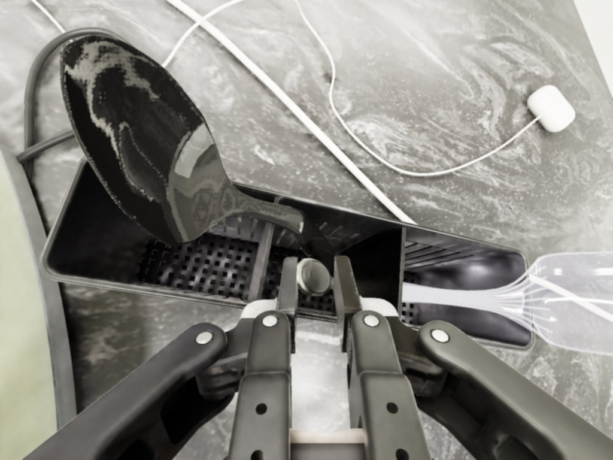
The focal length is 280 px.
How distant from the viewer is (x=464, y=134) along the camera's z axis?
34.1 centimetres

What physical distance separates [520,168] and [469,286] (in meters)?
0.23

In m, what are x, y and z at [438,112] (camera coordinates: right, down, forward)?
(0.158, -0.140, 0.340)

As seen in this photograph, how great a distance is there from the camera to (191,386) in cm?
9.3

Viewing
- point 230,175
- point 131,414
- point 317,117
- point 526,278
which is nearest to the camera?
point 131,414

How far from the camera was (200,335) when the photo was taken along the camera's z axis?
84 millimetres

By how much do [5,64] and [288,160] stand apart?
24.5 cm

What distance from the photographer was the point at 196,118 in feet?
0.39

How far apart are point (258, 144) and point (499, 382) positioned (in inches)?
10.01

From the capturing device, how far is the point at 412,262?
0.24 metres

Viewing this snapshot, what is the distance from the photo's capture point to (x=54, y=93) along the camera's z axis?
240 mm

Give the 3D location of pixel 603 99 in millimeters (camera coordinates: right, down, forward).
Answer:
(445, -195, 426)

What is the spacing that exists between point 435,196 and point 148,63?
29.2 centimetres

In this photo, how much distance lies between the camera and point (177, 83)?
0.342 ft

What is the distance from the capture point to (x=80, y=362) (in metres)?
0.20

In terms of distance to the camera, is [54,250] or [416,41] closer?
[54,250]

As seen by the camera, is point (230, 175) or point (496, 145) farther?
point (496, 145)
